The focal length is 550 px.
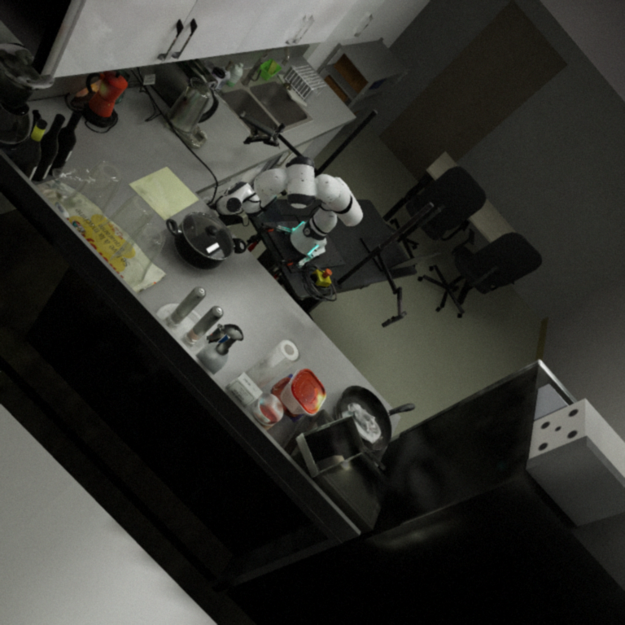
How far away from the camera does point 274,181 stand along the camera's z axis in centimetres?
228.4

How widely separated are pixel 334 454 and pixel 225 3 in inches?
68.40

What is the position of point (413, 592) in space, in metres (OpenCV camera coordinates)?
(0.376, 1.039, 2.033)

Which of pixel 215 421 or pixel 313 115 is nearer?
pixel 215 421

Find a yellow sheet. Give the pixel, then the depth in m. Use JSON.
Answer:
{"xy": [161, 190], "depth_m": 2.427}

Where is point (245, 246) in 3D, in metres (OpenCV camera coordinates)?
(-0.296, -0.289, 2.412)

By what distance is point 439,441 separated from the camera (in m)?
2.218

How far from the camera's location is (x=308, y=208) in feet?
10.189

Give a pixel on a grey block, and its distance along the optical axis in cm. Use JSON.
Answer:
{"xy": [547, 474], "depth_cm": 161.7}

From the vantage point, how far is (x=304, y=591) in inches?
91.39

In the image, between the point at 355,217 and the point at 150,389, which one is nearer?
the point at 150,389

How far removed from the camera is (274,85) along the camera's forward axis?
3775 mm

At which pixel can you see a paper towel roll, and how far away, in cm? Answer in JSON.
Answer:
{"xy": [273, 364], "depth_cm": 199.9}

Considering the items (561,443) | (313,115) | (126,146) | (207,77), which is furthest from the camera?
(313,115)

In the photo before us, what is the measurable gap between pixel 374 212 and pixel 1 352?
2.299m

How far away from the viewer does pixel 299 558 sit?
219.0 centimetres

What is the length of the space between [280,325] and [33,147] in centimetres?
117.9

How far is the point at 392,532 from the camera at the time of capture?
6.349 ft

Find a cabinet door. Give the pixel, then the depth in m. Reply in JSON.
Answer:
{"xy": [269, 21], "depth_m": 2.480}

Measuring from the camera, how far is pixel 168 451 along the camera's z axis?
247.0 centimetres

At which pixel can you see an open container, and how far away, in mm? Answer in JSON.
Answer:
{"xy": [312, 450], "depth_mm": 1974}

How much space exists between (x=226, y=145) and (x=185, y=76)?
15.59 inches

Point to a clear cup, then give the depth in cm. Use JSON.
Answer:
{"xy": [87, 204], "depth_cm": 200.3}
